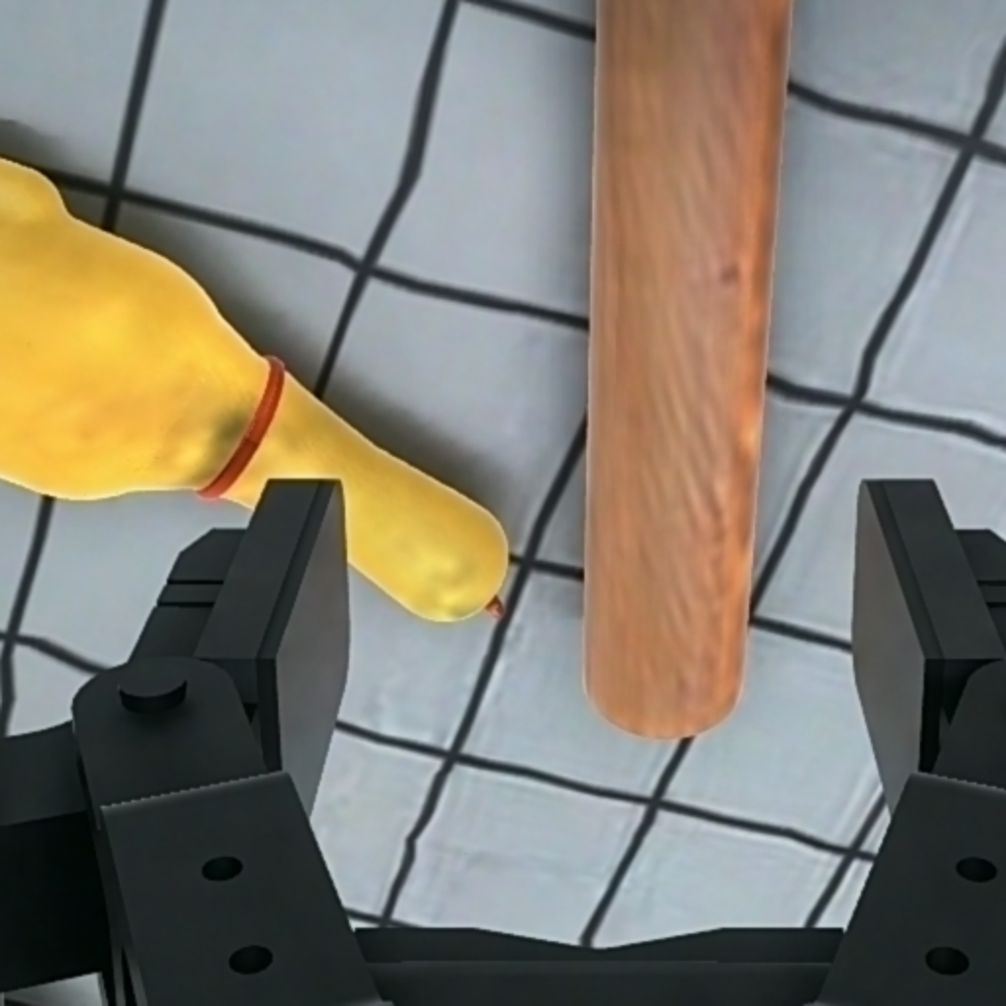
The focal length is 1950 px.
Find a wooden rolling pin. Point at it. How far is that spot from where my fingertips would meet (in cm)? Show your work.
Where the fingertips would meet: pixel (600, 584), depth: about 18.9 cm
Wooden rolling pin: pixel (708, 220), depth: about 25.6 cm
Ahead = object depth - fingertip depth = 25.6 - 18.9 = 6.7 cm
Right of the fingertips: about 1.4 cm
Down from the fingertips: about -3.6 cm
Total distance = sqrt(ahead^2 + right^2 + down^2) = sqrt(6.7^2 + 1.4^2 + (-3.6)^2) = 7.7 cm
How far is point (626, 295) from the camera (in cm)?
26.5
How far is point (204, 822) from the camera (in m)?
0.12
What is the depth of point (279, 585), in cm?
16.5
